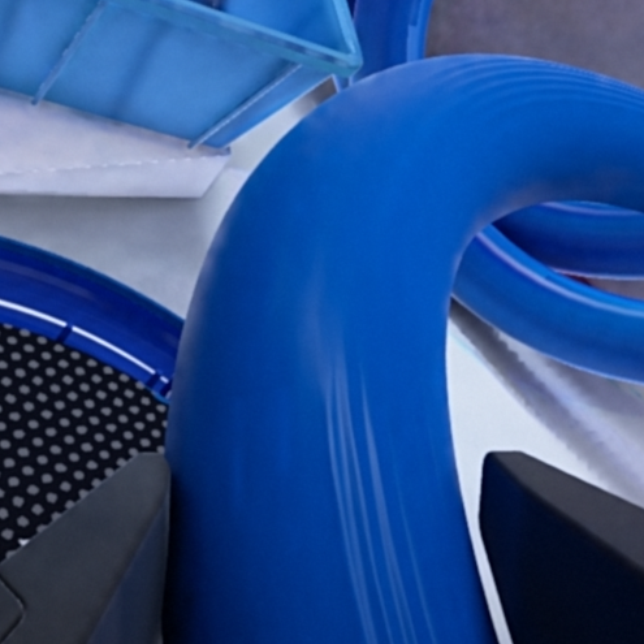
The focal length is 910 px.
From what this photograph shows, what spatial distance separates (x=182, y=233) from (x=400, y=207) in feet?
0.804

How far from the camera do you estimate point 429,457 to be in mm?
100

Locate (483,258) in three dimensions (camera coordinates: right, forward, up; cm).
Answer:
(7.2, 42.7, 2.9)

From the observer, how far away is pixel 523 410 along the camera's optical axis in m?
0.428

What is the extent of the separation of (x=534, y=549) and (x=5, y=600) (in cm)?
5.2

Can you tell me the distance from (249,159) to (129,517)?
350mm

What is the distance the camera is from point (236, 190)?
40.1 cm

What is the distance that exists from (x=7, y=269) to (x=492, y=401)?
225 mm

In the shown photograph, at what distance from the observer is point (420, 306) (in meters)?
0.118

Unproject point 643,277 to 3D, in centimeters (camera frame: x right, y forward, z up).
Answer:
(14.5, 44.2, 2.1)

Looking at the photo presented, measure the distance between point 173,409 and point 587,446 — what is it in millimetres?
364

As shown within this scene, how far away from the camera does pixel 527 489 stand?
0.095 m

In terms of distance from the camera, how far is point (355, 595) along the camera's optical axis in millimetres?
84

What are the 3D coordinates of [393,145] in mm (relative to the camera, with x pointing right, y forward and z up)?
(10, 140, 27)

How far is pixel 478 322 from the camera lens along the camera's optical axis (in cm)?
45.0

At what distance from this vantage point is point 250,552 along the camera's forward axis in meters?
0.087

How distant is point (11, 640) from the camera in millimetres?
61

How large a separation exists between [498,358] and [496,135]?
28.3 cm
